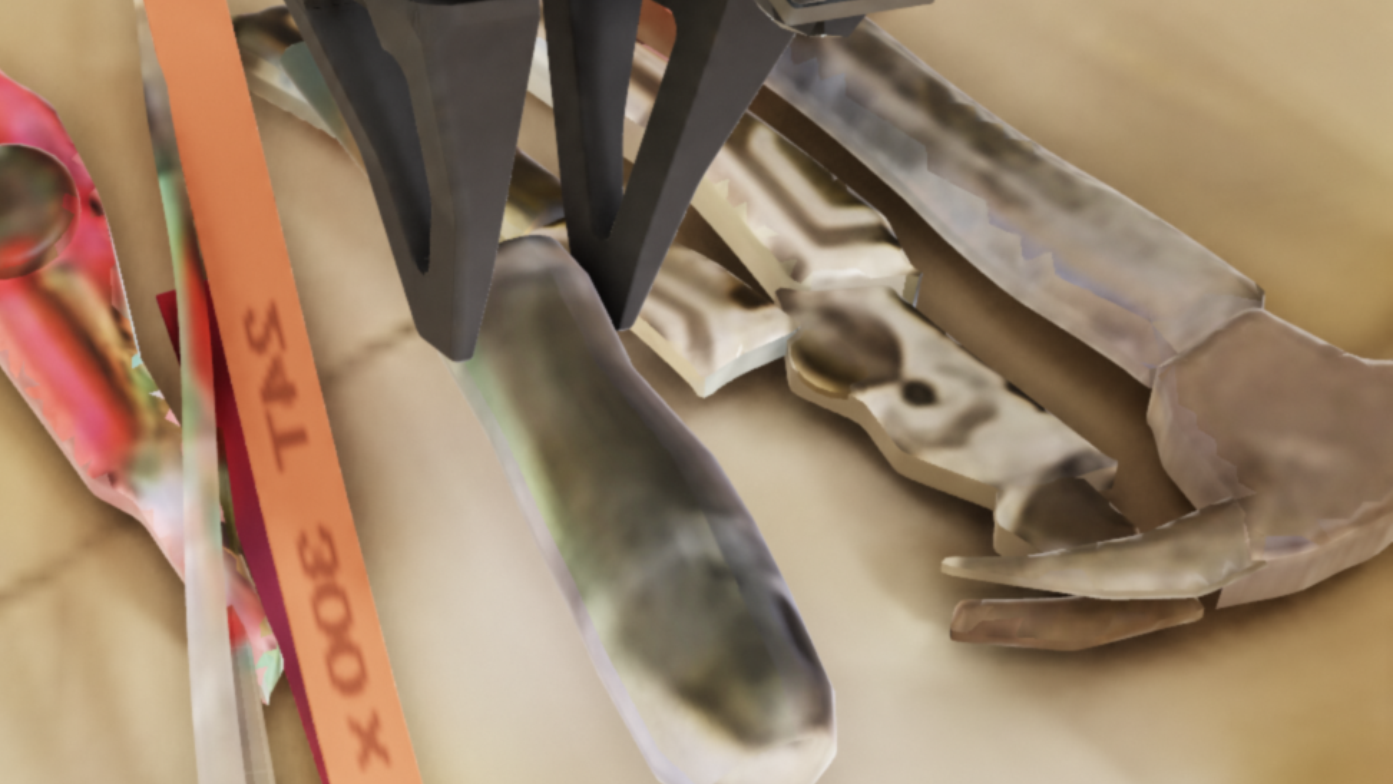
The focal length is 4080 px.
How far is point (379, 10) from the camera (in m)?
0.630
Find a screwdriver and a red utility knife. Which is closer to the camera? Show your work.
Screwdriver: at (725, 741), depth ≈ 63.3 cm
Red utility knife: at (40, 321), depth ≈ 72.6 cm
Compare the depths: 63.3 < 72.6
Closer to the camera: screwdriver
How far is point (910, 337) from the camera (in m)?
0.716
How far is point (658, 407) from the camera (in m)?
0.668
